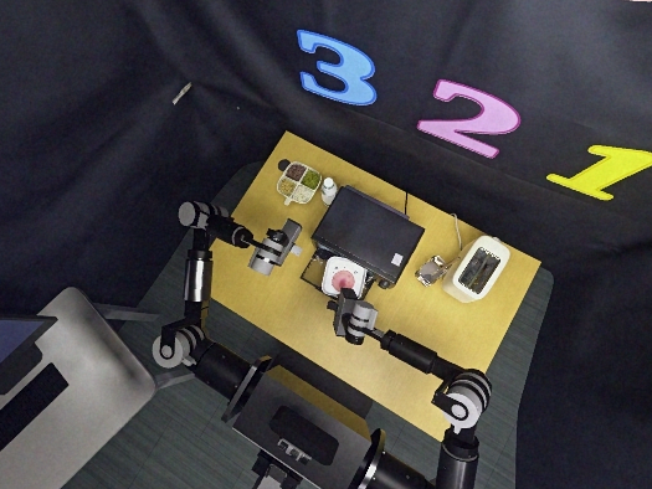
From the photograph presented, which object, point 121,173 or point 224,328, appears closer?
point 121,173

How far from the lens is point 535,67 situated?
0.898m

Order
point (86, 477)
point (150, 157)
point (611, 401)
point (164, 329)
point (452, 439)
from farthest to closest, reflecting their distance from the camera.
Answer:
1. point (86, 477)
2. point (150, 157)
3. point (611, 401)
4. point (164, 329)
5. point (452, 439)

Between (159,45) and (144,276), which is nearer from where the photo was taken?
(159,45)

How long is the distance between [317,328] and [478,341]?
0.618 metres

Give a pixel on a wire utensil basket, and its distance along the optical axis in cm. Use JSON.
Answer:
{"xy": [431, 264], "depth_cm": 152.5}

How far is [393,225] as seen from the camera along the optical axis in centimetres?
137.3

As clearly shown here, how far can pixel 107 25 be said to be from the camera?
115.0cm

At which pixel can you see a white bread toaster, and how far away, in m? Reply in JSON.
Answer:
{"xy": [472, 272], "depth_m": 1.418}

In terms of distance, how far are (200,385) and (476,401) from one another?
1.794 m

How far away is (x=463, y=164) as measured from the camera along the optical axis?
56.81 inches

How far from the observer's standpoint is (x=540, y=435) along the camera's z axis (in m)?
1.827

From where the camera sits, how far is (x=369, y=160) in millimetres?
1851

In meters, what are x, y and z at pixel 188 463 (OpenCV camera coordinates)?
(-0.777, 1.237, 2.084)

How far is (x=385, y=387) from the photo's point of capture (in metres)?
1.435

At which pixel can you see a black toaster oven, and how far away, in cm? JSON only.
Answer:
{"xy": [374, 235], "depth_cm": 136.8}

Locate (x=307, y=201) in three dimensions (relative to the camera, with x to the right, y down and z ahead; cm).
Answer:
(-7.9, -17.8, 159.5)

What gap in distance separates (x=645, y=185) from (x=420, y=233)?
2.102ft

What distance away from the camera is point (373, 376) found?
144.6 cm

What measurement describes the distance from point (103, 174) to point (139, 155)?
0.172 metres
